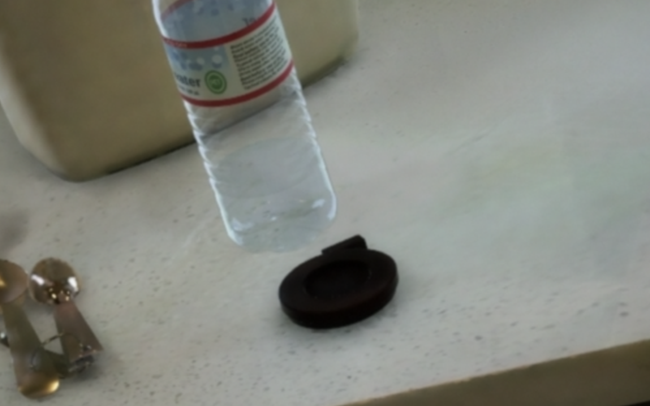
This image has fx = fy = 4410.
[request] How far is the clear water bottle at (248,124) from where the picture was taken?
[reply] 233 centimeters
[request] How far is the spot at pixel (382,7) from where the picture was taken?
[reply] 261 centimeters
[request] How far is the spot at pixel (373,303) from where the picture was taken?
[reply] 229 centimeters
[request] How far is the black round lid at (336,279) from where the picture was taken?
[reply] 232 centimeters
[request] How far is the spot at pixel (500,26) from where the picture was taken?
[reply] 255 centimeters
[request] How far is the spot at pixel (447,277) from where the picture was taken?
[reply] 231 centimeters
